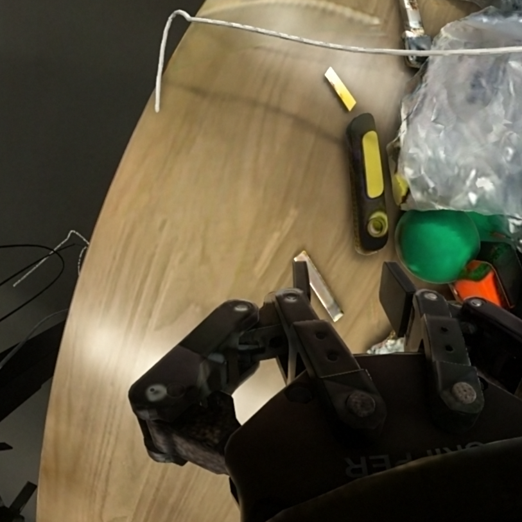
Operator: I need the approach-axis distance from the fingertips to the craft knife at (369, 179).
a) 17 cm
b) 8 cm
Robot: b) 8 cm
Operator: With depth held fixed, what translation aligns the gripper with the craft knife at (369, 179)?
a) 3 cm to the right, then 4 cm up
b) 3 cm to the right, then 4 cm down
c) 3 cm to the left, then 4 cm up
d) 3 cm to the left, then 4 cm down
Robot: a) 3 cm to the right, then 4 cm up
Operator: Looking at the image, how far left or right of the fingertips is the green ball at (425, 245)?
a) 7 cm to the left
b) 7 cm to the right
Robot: b) 7 cm to the right
